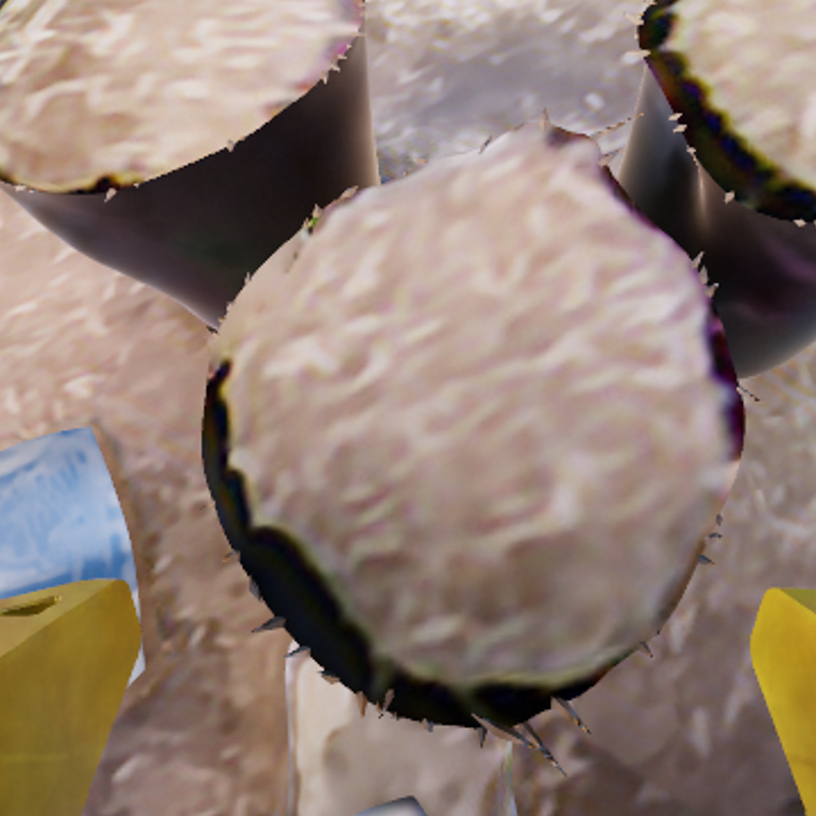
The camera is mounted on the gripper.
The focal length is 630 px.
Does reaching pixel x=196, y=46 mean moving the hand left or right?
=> Pretty sure it's left.
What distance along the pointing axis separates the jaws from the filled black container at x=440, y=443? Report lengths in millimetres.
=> Looks like 19 mm.
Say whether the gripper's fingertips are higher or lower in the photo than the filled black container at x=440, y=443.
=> The gripper's fingertips are lower in the photo.
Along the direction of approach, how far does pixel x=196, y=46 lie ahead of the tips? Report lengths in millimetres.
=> Pixel x=196, y=46 is 87 mm ahead.
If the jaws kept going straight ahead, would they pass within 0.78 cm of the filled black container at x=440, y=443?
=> No
